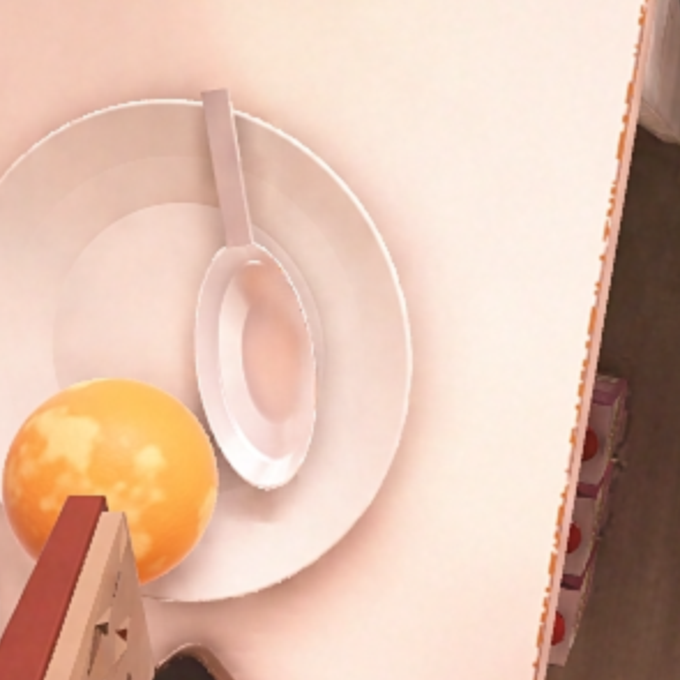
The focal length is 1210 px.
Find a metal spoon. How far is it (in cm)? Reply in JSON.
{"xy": [270, 369], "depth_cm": 46.9}
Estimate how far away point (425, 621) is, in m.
0.471
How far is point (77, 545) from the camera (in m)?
0.108
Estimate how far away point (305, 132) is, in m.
0.465
